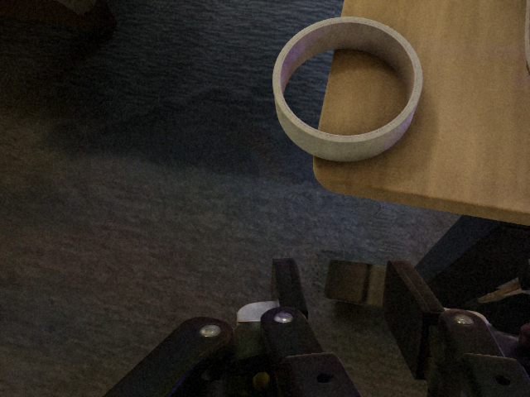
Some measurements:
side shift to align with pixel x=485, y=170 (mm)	right: 105
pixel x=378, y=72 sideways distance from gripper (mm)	right: 51
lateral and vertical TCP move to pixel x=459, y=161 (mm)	right: 91 / up: 20
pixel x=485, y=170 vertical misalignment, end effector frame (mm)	up: 16
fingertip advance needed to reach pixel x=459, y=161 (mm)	120
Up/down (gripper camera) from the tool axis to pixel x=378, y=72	up
